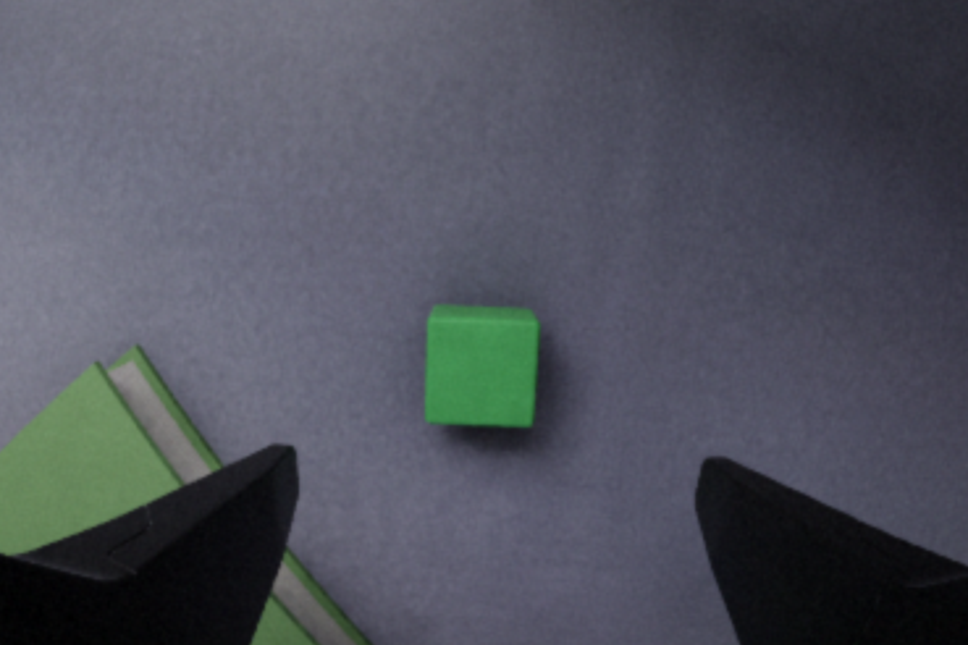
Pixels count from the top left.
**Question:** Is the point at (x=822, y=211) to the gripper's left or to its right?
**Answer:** right

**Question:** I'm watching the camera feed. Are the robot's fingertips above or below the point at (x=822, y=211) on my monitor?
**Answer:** below

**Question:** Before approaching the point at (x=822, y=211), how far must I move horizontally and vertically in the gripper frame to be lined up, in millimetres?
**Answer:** right: 97 mm and up: 47 mm

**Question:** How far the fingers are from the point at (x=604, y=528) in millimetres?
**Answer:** 84 mm

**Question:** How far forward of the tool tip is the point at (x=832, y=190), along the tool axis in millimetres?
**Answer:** 66 mm

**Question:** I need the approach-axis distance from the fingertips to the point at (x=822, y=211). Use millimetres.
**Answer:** 65 mm

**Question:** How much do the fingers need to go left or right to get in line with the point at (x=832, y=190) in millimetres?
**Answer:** right: 101 mm

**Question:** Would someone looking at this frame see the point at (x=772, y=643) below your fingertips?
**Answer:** yes

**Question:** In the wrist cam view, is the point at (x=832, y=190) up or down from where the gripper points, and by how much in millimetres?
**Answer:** up: 53 mm

